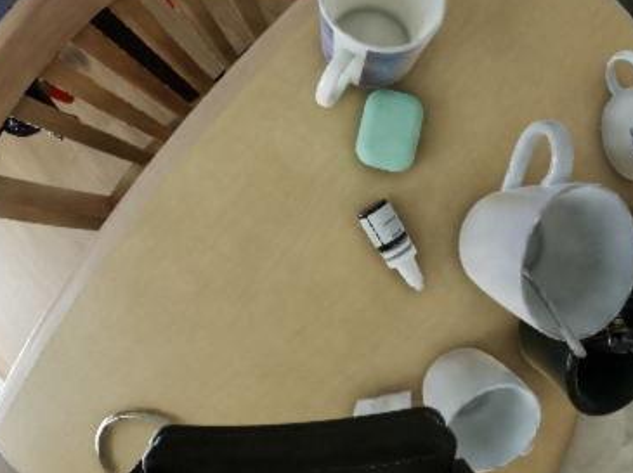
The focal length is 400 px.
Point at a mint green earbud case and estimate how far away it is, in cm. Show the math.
Position in the image: (387, 148)
Opposite edges: (381, 167), (398, 91)
Size in pixels = sqrt((398 - 381)^2 + (167 - 91)^2) = 78 px
True size ≈ 5.9 cm
Distance = focal length * true size / size in pixels = 400 * 5.9 / 78 = 30.3 cm
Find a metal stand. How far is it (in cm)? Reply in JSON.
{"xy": [103, 456], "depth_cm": 31.4}
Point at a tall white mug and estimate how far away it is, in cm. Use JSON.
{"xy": [580, 252], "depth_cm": 23.8}
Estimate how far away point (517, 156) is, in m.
0.245
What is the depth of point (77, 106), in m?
1.112
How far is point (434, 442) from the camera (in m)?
0.081
